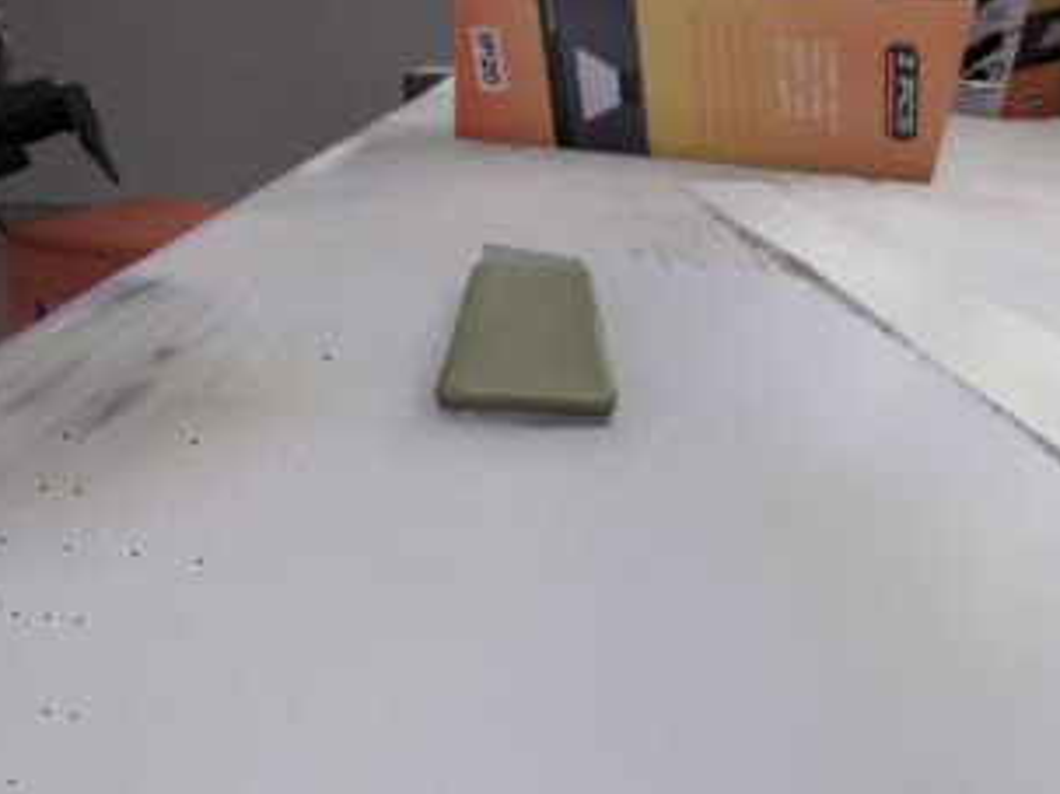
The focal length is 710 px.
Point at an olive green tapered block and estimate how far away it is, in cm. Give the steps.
Location: (550, 309)
Endpoints: (455, 326), (601, 331)
Span in the image = √((601 − 455)² + (331 − 326)²) = 146 px
Physical span ≈ 1.9 cm
Distance = focal length × physical span ÷ span in the image = 710 × 1.9 ÷ 146 = 9.2 cm
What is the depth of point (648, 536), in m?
0.06
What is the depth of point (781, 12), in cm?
22.2
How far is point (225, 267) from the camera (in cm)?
12.2
